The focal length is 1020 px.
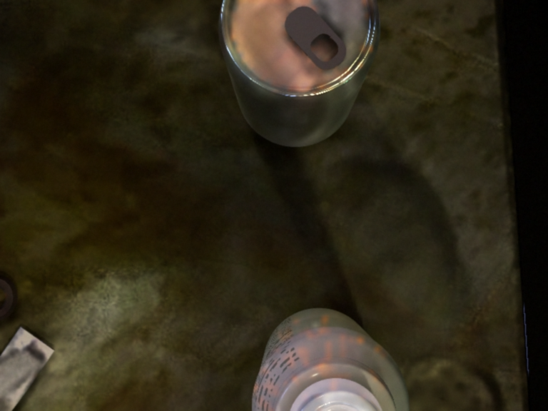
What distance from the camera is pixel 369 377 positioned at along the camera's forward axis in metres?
0.306

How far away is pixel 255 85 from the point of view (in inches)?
13.80

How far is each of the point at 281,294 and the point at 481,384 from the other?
105 millimetres

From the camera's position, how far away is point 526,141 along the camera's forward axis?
0.489m

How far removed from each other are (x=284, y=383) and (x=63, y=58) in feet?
0.806

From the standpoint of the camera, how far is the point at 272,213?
49.3 centimetres

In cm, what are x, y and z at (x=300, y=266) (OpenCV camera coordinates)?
(1.3, 2.9, 49.1)

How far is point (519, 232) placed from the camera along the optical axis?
1.600ft

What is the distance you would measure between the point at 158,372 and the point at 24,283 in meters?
0.078

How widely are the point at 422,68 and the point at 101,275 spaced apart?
0.185 m

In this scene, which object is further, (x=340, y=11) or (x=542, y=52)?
(x=542, y=52)

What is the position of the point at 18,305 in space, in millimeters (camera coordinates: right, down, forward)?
(-123, 48, 492)

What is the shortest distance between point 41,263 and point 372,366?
0.222m

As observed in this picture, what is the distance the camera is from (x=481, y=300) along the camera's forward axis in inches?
19.26

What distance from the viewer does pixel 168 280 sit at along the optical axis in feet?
1.613

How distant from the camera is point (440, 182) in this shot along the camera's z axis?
1.615 ft

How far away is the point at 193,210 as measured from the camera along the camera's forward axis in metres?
0.493

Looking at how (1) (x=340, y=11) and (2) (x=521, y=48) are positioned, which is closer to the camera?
(1) (x=340, y=11)

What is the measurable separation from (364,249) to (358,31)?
0.165 m

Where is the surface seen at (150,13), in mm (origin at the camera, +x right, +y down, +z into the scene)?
(-60, -94, 498)
